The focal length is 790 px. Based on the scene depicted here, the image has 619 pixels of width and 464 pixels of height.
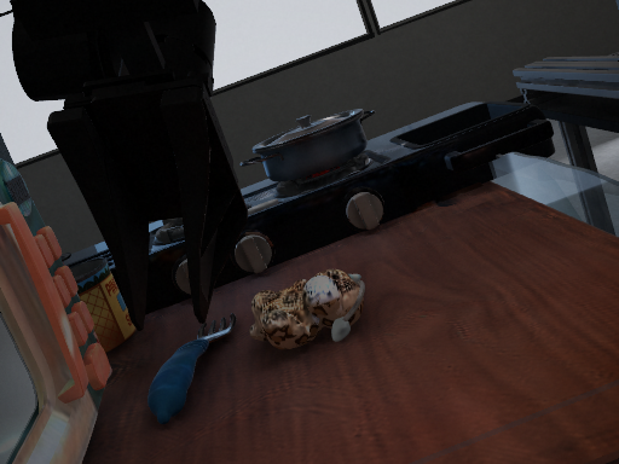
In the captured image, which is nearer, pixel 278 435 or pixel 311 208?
pixel 278 435

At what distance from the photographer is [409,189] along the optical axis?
2.055 ft

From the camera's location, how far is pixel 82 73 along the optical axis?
489 mm

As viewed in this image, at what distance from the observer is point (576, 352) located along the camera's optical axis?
0.318 metres

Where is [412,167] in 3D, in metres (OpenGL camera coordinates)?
(0.082, 0.051, -0.625)

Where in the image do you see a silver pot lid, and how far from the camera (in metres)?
(311,129), 0.645 metres

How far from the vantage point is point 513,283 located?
41.1 centimetres

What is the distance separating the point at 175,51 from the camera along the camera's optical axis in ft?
1.526

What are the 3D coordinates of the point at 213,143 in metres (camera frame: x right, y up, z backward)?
(-0.052, 0.048, -0.428)

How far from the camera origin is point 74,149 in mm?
415

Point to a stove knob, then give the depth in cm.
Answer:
(259,259), 60.3 cm

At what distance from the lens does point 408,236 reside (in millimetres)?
567

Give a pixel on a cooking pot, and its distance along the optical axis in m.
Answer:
(329, 140), 0.629 m

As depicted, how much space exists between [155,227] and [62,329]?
378 millimetres

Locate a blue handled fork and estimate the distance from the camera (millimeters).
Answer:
[172,370], 413 millimeters

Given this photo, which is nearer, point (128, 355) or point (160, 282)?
point (128, 355)

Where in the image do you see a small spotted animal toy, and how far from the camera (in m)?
(282,322), 0.407 m

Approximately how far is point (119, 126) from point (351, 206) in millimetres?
232

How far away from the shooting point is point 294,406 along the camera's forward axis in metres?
0.362

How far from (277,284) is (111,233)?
16.8 centimetres

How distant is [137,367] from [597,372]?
0.980ft
